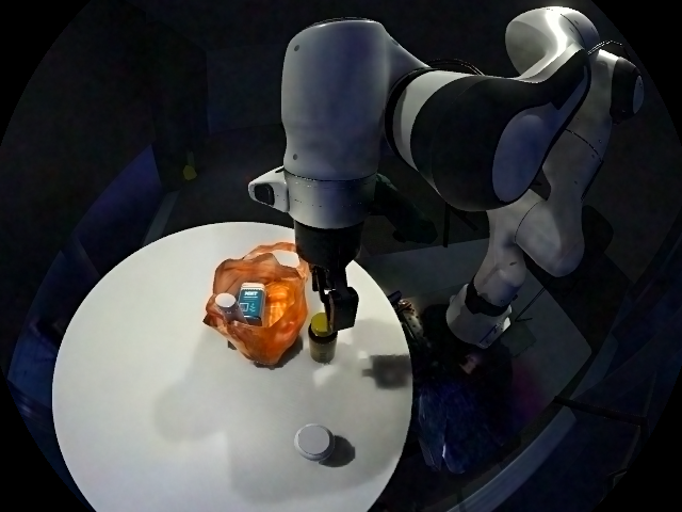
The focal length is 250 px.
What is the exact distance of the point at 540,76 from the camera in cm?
9.9

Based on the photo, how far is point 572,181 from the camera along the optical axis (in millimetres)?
279

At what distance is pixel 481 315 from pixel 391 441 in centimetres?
35.0

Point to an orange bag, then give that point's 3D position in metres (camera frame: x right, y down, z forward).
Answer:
[270,337], at (-0.128, 0.147, 0.417)

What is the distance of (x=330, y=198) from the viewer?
19.6 centimetres

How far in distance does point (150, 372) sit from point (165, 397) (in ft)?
0.23

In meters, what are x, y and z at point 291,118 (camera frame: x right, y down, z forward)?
(-0.037, -0.103, 0.163)

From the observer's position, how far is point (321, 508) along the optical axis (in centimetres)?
23.2

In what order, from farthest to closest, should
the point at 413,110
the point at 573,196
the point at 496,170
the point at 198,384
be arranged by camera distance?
1. the point at 198,384
2. the point at 573,196
3. the point at 413,110
4. the point at 496,170

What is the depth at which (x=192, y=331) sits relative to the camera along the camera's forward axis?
45.4 centimetres

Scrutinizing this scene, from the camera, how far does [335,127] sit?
0.519 feet

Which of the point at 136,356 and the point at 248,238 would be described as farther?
the point at 248,238

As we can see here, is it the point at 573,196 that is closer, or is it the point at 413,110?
the point at 413,110

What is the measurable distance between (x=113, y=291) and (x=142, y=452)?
1.539 feet

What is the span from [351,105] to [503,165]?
107 mm

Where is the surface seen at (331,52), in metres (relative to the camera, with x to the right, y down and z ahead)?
(-0.006, -0.134, 0.124)

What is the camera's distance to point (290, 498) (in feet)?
0.79

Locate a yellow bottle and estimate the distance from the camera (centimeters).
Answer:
[322, 350], 39.6 centimeters

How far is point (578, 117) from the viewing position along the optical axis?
0.24 m
